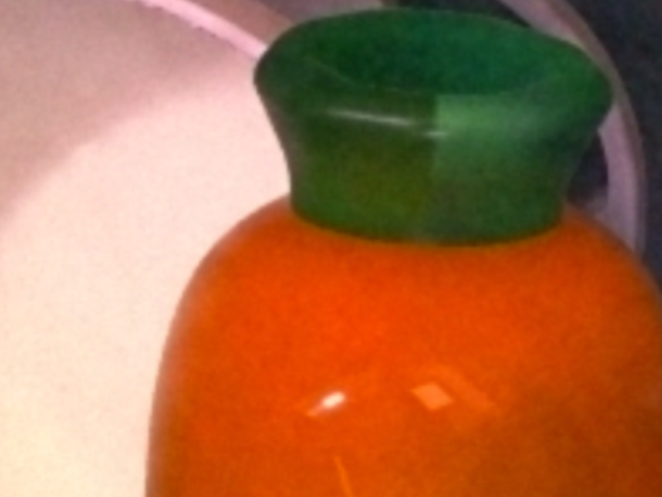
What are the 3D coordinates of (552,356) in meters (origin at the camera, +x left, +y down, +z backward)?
(-0.013, 0.006, -0.124)

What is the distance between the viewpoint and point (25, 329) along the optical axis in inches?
10.47

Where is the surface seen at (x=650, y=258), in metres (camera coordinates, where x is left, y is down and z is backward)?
(-0.038, 0.001, -0.246)

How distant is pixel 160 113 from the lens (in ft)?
0.830

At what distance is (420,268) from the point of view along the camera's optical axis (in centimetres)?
12.6

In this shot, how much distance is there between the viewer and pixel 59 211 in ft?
0.853

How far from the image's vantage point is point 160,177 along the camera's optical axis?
0.838 ft

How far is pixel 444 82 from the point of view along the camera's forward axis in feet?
0.444

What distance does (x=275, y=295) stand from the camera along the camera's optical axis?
0.127m

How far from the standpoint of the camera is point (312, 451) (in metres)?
0.123

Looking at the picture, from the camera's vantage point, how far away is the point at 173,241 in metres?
0.257
